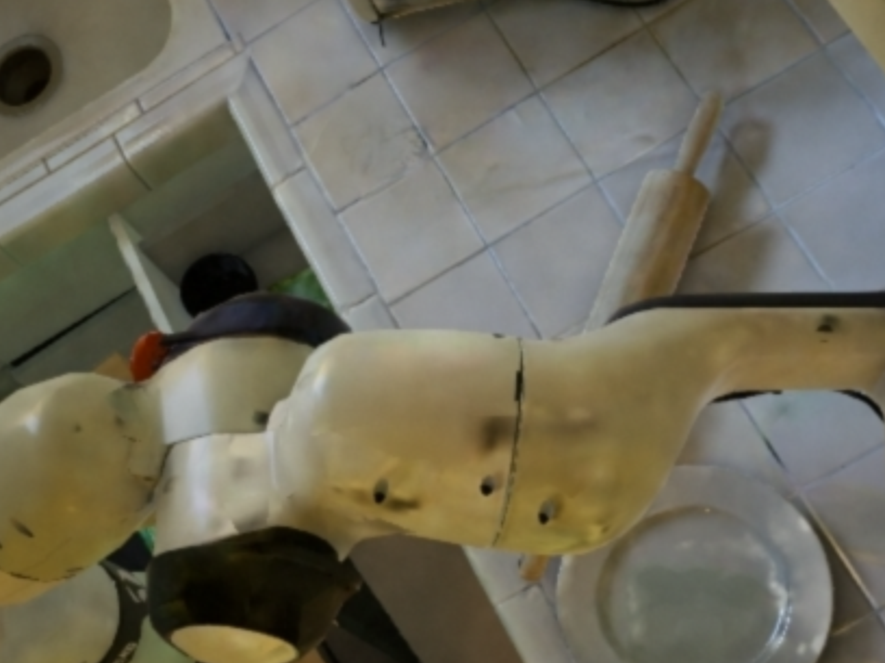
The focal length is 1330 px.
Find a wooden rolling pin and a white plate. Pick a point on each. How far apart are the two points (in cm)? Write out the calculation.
Wooden rolling pin: pixel (643, 248), depth ≈ 109.2 cm
White plate: pixel (742, 568), depth ≈ 105.2 cm
Offset in the image plane ≈ 27.1 cm
Depth offset = 109.2 − 105.2 = 4.0 cm
Straight-line distance = √(offset in the image plane² + depth offset²) = √(27.1² + 4.0²) = 27.4 cm
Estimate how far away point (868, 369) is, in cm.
72.5
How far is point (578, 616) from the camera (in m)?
1.066
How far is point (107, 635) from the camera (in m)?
1.098
